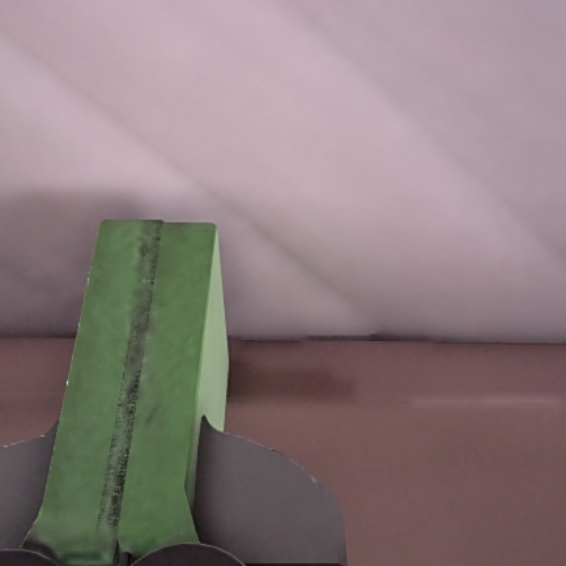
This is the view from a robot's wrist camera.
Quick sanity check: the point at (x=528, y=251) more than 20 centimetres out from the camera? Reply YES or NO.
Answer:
NO
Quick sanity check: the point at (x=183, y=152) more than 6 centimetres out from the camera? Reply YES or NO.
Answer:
YES
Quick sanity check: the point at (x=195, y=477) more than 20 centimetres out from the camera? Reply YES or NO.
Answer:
NO
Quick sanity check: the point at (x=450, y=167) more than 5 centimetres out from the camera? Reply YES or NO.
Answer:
YES
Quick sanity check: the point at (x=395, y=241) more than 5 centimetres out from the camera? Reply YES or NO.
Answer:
YES
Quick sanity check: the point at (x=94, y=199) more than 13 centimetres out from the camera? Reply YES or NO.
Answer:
NO
